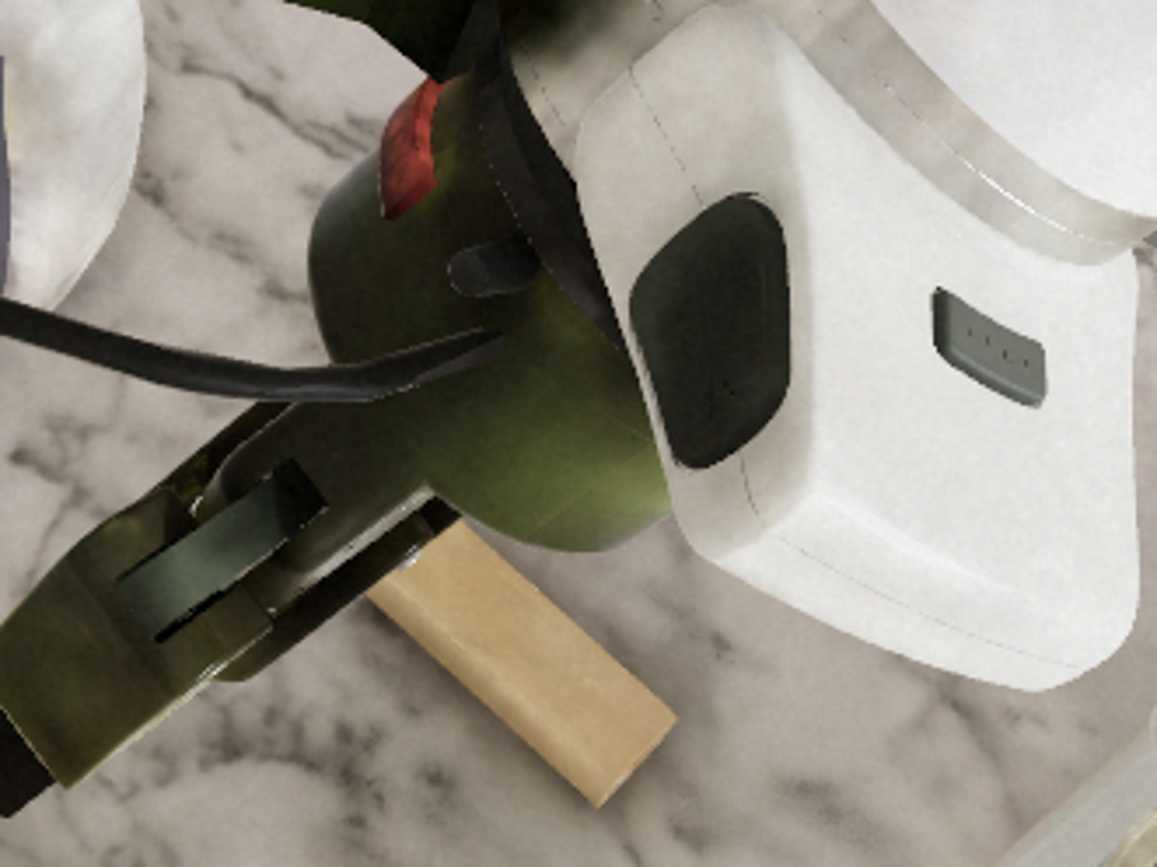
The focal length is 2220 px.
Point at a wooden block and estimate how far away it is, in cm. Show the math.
Pixel: (484, 651)
Endpoints: (482, 700), (562, 613)
Size in pixels = √((562 − 482)² + (700 − 613)²) = 118 px
True size ≈ 2.7 cm
Depth = focal length × true size / size in pixels = 2220 × 2.7 / 118 = 50.8 cm
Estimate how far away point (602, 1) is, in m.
0.286
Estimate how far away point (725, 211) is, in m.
0.265
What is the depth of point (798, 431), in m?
0.247
